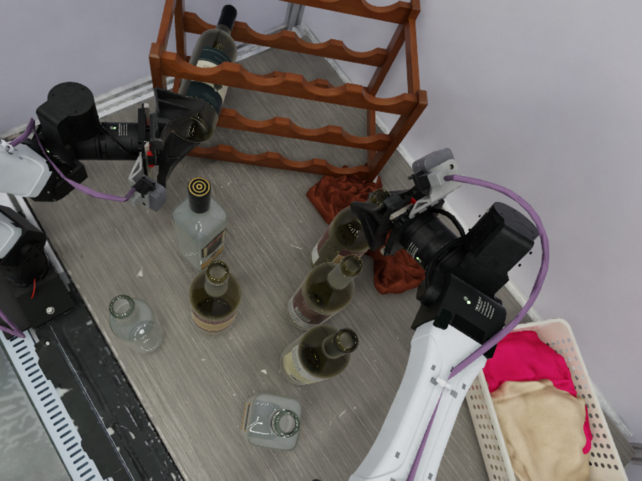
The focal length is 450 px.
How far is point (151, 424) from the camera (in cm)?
72.7
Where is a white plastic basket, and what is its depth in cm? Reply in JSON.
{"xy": [555, 334], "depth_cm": 85.0}
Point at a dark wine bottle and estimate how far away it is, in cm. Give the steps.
Location: (318, 356)
Edges: (303, 333), (336, 375)
Size in pixels = sqrt((336 - 303)^2 + (375 - 333)^2) = 53 px
Actual size ≈ 7.2 cm
Distance = focal length * actual size / size in pixels = 450 * 7.2 / 53 = 61.1 cm
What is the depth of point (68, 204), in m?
0.826
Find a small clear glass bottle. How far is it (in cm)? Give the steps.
Location: (140, 324)
Edges: (122, 341), (150, 305)
Size in pixels = sqrt((150 - 122)^2 + (341 - 305)^2) = 46 px
Actual size ≈ 5.9 cm
Distance = focal length * actual size / size in pixels = 450 * 5.9 / 46 = 57.7 cm
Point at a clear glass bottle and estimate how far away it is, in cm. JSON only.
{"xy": [280, 412], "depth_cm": 50.5}
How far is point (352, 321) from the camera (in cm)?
84.3
